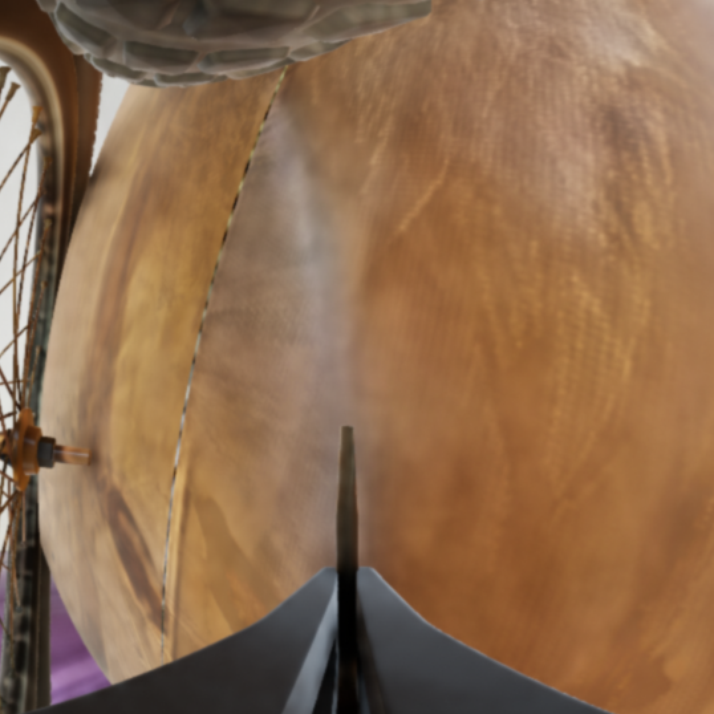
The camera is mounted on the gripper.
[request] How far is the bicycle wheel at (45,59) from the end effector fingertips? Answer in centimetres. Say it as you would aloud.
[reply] twenty-four centimetres
